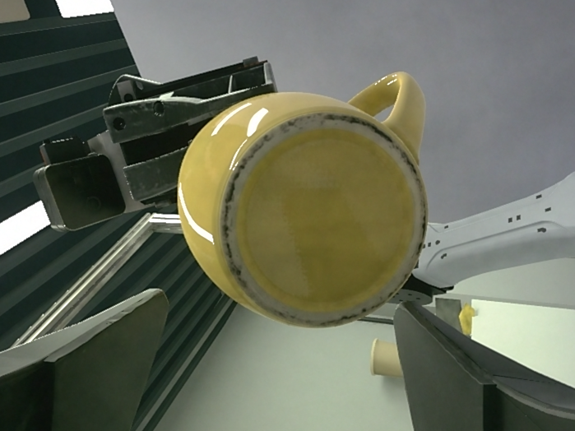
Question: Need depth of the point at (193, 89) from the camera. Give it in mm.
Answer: The range from the camera to the point at (193, 89) is 237mm.

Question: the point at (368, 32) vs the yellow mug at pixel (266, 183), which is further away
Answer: As for the point at (368, 32) and the yellow mug at pixel (266, 183), the farther away is the point at (368, 32).

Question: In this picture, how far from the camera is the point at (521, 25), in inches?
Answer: Along the camera's viewing axis, the point at (521, 25) is 21.7in out.

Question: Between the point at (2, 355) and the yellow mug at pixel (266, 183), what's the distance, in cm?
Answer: The 3D distance between the point at (2, 355) and the yellow mug at pixel (266, 183) comes to 6.8cm.

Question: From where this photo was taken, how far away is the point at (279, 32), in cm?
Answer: The point at (279, 32) sits 68.7cm from the camera.

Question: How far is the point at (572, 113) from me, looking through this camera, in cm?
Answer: Measured from the camera, the point at (572, 113) is 58.3cm away.

